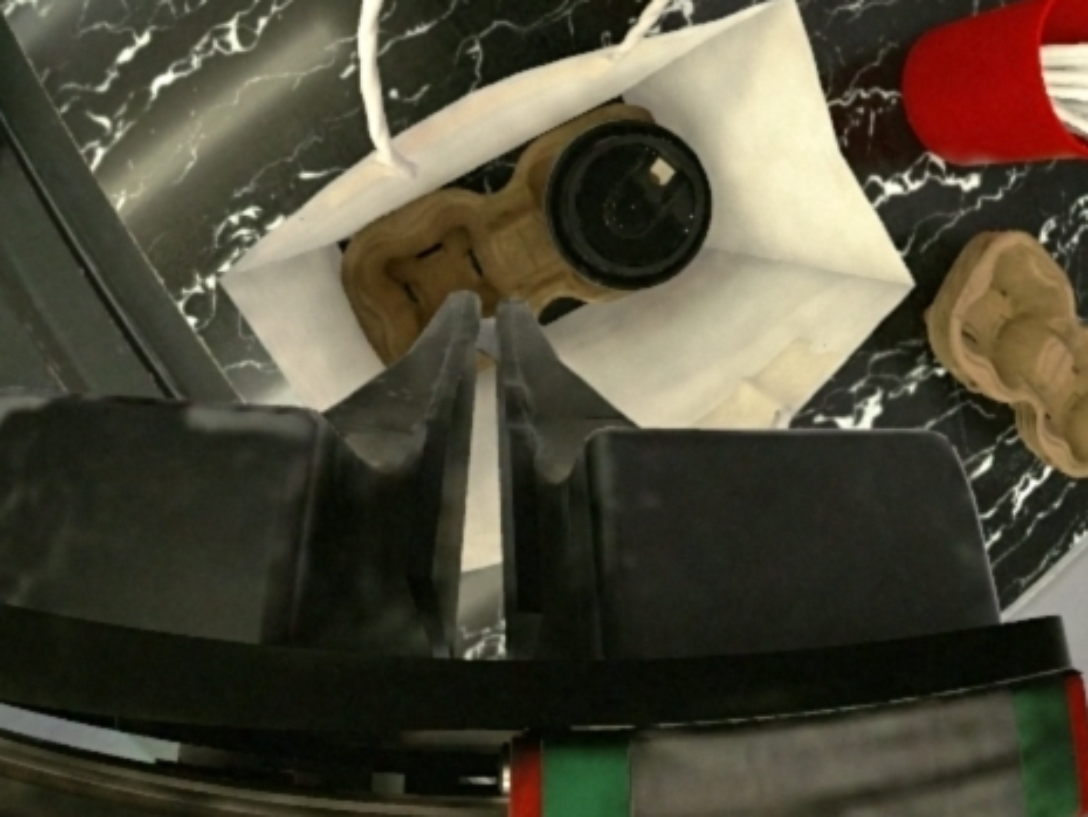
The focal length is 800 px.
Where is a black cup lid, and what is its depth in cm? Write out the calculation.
Position in the image: (604, 197)
Edges: (627, 119), (627, 290)
Size in pixels = 290 − 119 = 171 px
Actual size ≈ 8.9 cm
Distance from the camera = focal length × actual size ÷ size in pixels = 800 × 8.9 ÷ 171 = 41.6 cm
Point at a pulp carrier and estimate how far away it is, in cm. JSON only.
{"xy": [1025, 277], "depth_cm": 48.6}
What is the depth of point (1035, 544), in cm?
58.0
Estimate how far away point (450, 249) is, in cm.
49.5
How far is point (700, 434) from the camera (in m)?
0.038
